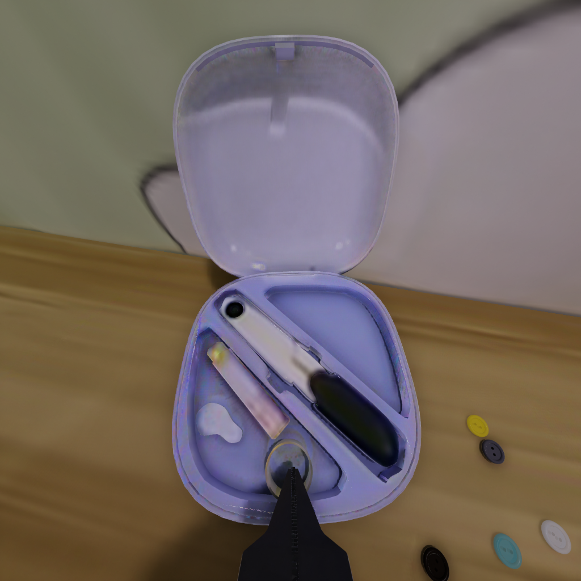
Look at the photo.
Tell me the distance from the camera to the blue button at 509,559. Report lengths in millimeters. 100 millimeters
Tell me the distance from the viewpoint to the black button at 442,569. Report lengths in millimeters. 99 millimeters
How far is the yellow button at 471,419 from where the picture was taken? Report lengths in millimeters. 129 millimeters
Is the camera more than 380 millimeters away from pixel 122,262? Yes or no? no
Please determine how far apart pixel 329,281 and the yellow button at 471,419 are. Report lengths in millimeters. 122 millimeters
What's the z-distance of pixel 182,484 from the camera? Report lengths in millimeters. 117 millimeters
